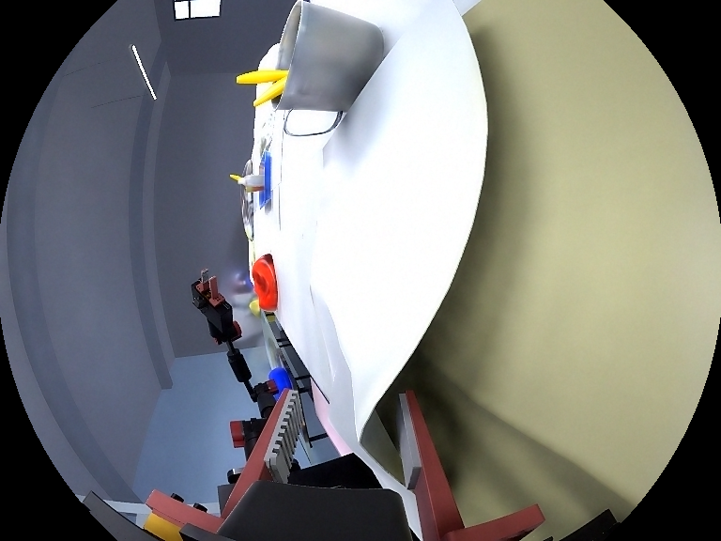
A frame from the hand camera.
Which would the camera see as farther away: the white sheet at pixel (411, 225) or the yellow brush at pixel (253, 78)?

the yellow brush

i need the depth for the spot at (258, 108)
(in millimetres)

~796 millimetres

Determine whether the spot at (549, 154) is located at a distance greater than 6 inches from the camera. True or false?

false

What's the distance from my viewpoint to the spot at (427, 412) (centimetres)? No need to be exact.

~17 centimetres

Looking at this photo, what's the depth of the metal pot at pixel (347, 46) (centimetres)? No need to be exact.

~17 centimetres

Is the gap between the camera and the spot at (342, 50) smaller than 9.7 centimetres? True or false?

false

